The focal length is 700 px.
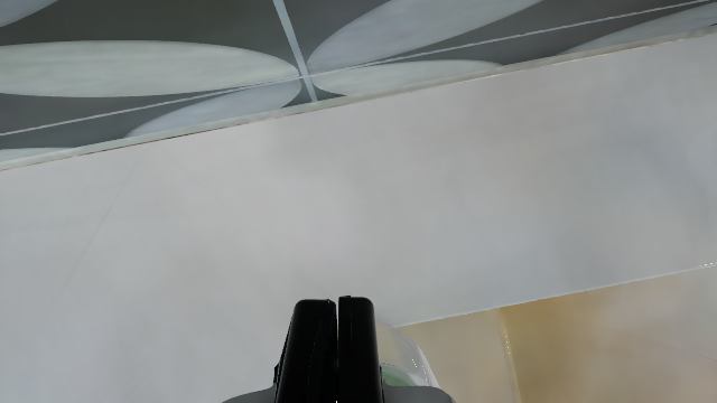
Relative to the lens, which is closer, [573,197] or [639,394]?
[573,197]

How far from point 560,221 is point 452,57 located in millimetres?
107

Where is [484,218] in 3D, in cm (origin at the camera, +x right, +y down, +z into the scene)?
(6.5, 0.9, 36.2)

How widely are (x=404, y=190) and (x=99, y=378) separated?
0.185 meters

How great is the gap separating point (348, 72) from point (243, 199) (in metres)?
0.096

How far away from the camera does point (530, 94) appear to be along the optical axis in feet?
1.196

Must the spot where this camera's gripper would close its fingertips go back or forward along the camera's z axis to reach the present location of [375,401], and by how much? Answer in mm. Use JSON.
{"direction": "back", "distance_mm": 36}

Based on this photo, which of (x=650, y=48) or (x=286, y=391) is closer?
(x=286, y=391)

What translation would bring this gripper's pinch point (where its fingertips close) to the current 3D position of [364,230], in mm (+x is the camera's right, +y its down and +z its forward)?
(7, -14, 227)

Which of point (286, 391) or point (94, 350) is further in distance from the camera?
point (94, 350)

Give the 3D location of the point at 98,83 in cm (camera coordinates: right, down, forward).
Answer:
(-9.3, -4.2, 24.9)

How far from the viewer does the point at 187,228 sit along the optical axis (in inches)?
14.28

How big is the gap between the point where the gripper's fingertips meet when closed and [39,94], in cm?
17.2

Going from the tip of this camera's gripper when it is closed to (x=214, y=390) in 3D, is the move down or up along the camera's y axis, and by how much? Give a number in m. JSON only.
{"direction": "down", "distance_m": 0.069}

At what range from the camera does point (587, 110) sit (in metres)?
0.364

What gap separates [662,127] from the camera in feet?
1.193

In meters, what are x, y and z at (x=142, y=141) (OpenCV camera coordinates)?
(-0.112, -0.031, 0.364)

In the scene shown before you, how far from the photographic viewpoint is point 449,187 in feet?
1.191

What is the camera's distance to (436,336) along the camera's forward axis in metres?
0.414

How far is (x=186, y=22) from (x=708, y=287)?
42.1 centimetres

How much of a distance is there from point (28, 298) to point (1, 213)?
4.6 centimetres

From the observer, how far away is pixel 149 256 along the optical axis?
1.189ft

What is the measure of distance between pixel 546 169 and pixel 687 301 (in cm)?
19.9

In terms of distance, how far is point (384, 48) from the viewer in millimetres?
279

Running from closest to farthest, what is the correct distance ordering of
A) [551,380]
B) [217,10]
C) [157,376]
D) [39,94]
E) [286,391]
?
[286,391]
[217,10]
[39,94]
[157,376]
[551,380]

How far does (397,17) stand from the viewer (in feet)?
0.783

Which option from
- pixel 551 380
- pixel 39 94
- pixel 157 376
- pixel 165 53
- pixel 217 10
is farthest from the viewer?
pixel 551 380
